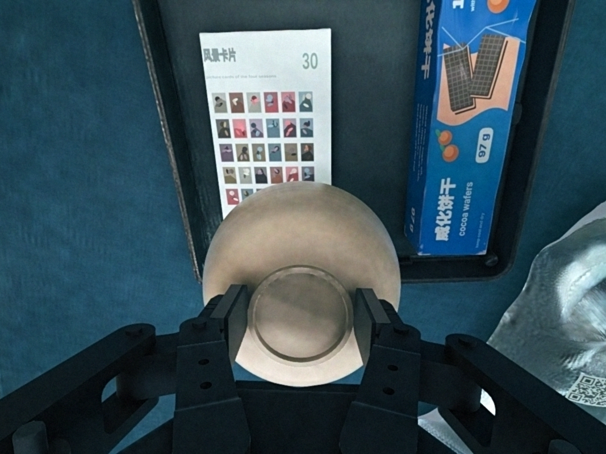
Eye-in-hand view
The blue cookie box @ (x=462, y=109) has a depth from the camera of 228 mm.
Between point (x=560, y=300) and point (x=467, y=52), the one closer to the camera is point (x=467, y=52).
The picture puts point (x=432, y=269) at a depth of 317 mm.
